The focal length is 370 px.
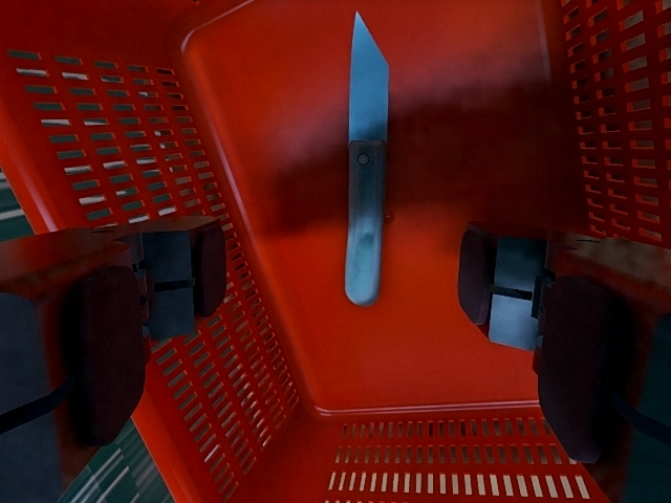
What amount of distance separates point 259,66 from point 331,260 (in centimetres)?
12.2

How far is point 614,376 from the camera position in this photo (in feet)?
0.18

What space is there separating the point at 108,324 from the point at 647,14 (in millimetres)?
172

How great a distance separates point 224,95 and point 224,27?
1.41 inches

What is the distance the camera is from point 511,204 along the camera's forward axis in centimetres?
19.7

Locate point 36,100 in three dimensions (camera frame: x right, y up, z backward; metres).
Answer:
(-0.127, 0.064, -0.157)

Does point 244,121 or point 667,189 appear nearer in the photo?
point 667,189

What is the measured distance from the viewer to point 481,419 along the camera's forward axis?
0.775ft

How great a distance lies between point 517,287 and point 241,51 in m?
0.19

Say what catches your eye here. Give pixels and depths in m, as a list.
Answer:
- red plastic basket [284,79]: 0.208 m
- grey handled knife [361,178]: 0.206 m

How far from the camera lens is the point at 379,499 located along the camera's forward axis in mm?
216

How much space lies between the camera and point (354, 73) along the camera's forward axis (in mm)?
195

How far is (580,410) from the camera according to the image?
60 mm

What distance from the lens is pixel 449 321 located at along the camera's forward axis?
0.23 m

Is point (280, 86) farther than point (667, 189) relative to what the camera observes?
Yes

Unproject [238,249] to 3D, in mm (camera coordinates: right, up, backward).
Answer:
(-64, 1, -242)

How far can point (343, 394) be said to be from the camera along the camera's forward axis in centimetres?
27.0

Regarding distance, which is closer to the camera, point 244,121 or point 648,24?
point 648,24
